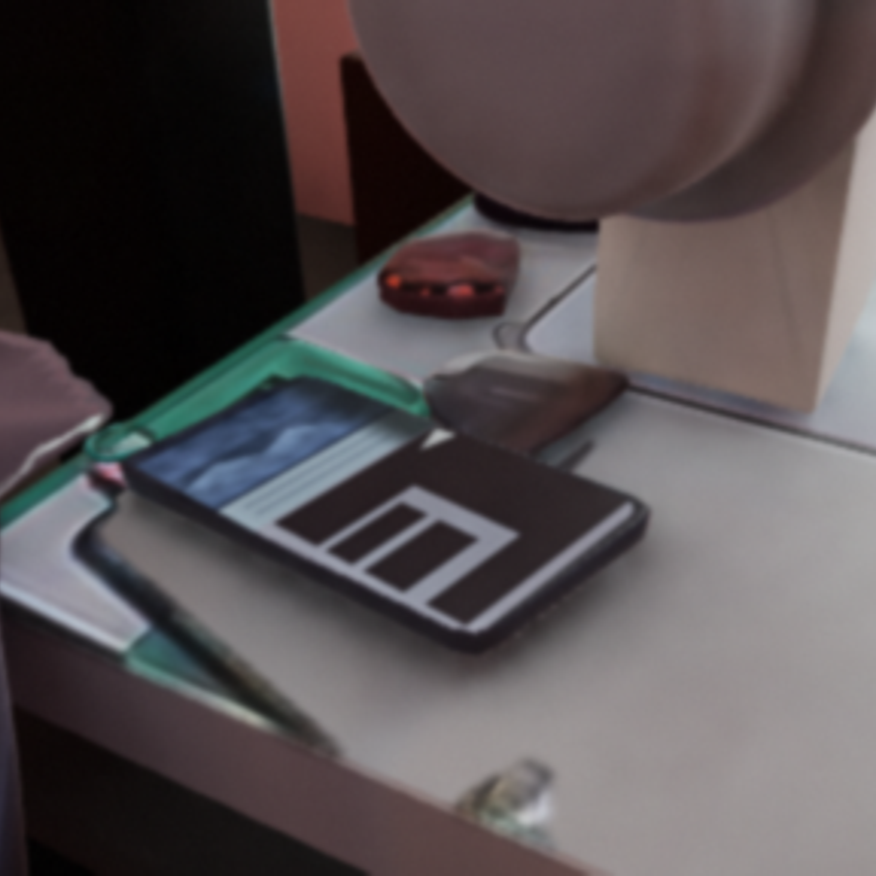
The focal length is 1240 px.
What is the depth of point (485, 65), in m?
0.27
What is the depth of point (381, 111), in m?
1.41
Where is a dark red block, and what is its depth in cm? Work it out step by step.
Location: (424, 287)
Endpoints: (377, 273), (516, 273)
Size in the image = 516 - 377 = 139 px
Actual size: about 5.8 cm
Depth = focal length * actual size / size in the image = 1240 * 5.8 / 139 = 51.7 cm
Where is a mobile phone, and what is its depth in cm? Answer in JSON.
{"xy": [287, 448], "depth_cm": 40.3}
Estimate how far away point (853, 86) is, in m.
0.30
